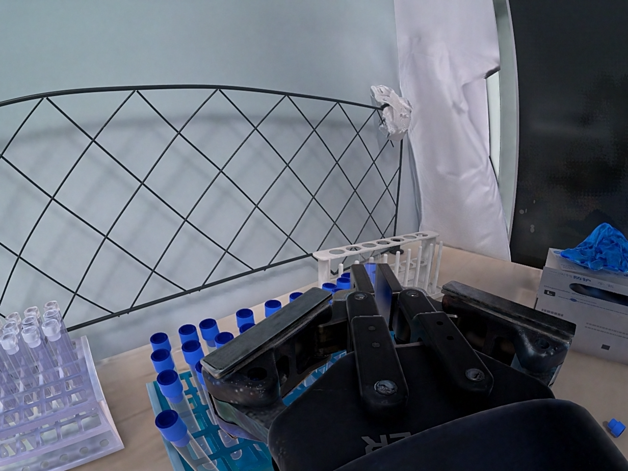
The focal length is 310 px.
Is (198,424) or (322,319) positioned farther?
(198,424)

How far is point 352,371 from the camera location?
84 mm

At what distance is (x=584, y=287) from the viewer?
34.1cm

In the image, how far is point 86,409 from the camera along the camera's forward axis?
0.165 metres

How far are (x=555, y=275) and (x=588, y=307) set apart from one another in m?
0.104

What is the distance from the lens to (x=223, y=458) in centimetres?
16.8

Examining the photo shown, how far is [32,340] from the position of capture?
0.165 metres

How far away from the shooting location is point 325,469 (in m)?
0.052

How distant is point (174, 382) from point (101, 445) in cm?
15.9

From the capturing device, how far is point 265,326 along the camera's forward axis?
0.321ft

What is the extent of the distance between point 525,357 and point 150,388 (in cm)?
24.2

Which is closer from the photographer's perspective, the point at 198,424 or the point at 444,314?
the point at 444,314

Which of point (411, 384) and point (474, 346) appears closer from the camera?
point (411, 384)

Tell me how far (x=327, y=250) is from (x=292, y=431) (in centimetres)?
33.7

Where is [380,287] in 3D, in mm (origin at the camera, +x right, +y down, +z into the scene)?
(35, 27, 155)

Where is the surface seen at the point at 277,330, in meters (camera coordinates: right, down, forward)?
(-0.012, 0.031, 0.096)

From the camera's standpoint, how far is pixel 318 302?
112 mm
